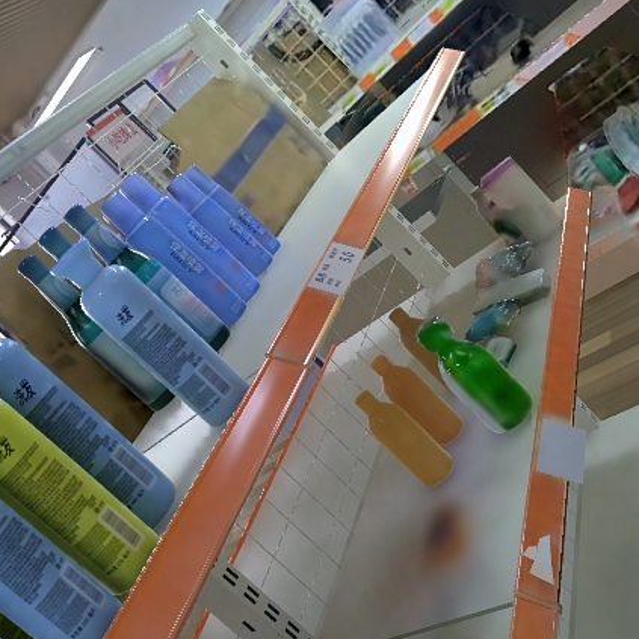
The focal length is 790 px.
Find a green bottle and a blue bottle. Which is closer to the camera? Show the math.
Green bottle: at (484, 370), depth ≈ 95.7 cm
Blue bottle: at (203, 384), depth ≈ 64.3 cm
Depths: 64.3 < 95.7
Answer: blue bottle
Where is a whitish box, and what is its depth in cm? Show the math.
Position in the image: (530, 219)
Edge pixels: (493, 169), (551, 233)
Size in pixels = √((551 − 493)² + (233 − 169)²) = 86 px
True size ≈ 14.8 cm
Depth = focal length × true size ÷ size in pixels = 790 × 14.8 ÷ 86 = 136.0 cm
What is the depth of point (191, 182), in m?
1.123
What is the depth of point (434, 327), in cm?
95.8
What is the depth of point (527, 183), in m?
1.310
